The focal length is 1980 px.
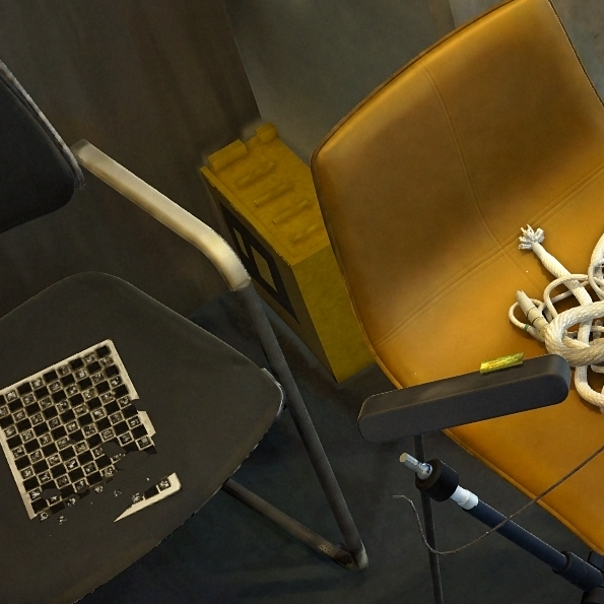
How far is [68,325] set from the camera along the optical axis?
2788 millimetres

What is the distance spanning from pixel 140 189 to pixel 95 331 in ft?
0.80

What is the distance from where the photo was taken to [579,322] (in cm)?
221.0

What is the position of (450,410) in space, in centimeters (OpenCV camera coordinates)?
(11.9, 8.7, 158.0)

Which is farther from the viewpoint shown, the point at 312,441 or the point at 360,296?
the point at 312,441

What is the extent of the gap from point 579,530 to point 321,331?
1.14 metres

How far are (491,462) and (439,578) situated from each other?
20.99 inches

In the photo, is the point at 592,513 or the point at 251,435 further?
the point at 251,435

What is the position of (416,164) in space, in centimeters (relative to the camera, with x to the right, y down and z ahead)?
(12.8, -15.2, 219.6)

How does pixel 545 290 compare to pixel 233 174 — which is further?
pixel 233 174

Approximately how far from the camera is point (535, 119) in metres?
2.27

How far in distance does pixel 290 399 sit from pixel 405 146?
1.956ft

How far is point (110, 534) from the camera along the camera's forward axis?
8.304ft

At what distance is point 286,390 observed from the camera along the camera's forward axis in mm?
2663

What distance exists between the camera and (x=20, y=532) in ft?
8.41

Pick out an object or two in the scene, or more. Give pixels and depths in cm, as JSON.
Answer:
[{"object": "black armchair", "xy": [208, 399], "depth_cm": 262.5}, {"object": "white ropes", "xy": [546, 307], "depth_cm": 226.9}, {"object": "thick white rope", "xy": [583, 353], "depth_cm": 215.2}, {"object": "checkerboard sheet", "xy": [95, 389], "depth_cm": 269.5}]

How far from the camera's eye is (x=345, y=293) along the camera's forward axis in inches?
121.99

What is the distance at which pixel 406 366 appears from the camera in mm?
2220
